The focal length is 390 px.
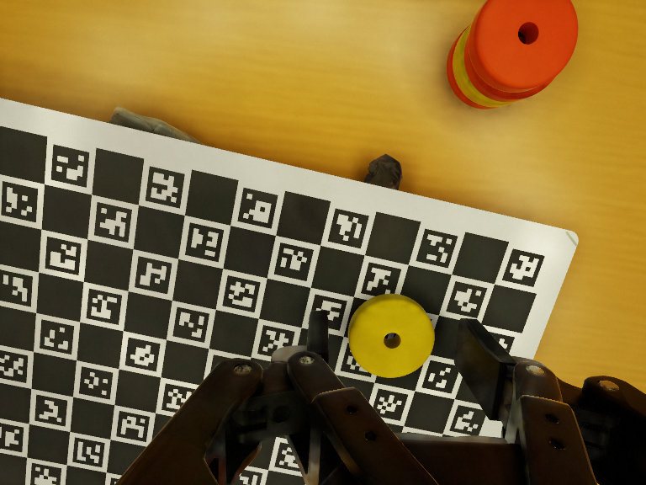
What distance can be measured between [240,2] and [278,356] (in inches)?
6.00

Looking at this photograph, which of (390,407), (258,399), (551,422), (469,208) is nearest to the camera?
(551,422)

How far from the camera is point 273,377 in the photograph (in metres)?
0.118

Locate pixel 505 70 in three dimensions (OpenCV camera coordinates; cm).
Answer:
(6.7, -6.3, 14.3)

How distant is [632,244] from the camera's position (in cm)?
19.3

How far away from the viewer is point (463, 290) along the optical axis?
175 millimetres

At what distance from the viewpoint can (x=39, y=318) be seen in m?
0.179

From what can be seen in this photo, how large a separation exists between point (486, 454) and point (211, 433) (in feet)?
0.203

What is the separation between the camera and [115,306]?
177 millimetres

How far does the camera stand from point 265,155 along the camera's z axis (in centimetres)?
18.3

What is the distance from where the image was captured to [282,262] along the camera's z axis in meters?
0.172

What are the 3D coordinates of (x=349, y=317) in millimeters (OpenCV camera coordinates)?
(12, 34, 178)

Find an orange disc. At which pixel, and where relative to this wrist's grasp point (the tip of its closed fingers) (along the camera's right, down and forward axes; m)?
(499, 70), offset (0.036, -0.102, -0.025)

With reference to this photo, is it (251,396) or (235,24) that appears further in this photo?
(235,24)

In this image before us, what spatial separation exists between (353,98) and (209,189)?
7.8cm

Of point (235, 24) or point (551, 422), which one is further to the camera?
point (235, 24)

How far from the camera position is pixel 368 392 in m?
0.187

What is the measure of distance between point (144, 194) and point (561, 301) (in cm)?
20.6
